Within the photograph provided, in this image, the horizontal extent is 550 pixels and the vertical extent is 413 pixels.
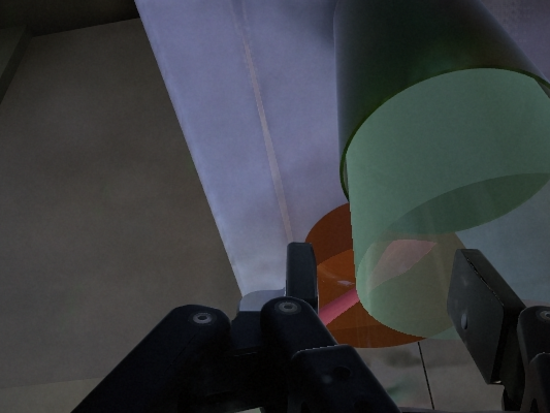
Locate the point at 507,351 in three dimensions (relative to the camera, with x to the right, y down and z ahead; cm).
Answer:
(5.5, 3.4, 13.4)

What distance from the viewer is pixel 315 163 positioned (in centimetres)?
33.2

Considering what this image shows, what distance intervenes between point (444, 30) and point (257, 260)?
24.0cm

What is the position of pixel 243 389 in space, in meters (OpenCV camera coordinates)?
(-0.007, 0.039, 0.121)

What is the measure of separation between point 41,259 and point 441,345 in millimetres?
549

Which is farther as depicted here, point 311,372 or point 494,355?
point 494,355

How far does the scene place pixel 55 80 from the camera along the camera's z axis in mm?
1121

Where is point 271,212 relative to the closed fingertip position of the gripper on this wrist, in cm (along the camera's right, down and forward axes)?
(-3.4, -1.7, 18.5)

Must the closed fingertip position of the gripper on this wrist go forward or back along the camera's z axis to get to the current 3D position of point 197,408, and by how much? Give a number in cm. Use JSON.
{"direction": "back", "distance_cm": 5.4}

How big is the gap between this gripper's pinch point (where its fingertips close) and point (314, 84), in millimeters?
145

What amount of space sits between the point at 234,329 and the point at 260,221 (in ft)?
0.784

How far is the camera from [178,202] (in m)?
0.830

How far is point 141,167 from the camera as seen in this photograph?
0.897 meters

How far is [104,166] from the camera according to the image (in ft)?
2.999

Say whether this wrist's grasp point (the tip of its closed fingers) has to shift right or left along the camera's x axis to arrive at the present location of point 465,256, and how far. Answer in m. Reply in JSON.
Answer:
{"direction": "right", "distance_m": 0.022}

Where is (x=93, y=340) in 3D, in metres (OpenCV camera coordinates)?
(-0.223, 0.164, 0.694)

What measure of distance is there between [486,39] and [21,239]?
798 millimetres

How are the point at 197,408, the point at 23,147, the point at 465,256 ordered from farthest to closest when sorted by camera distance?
the point at 23,147
the point at 465,256
the point at 197,408

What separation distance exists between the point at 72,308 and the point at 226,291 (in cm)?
20.5

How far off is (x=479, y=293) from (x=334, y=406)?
0.244 feet

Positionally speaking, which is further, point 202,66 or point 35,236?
point 35,236

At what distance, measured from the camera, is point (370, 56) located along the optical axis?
0.195 meters

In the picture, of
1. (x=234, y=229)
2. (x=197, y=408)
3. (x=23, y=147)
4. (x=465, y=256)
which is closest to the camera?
(x=197, y=408)

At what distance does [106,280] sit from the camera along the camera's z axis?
754 mm

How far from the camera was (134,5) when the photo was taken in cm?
122.2

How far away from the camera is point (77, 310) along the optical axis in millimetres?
729

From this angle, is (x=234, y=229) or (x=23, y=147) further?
(x=23, y=147)
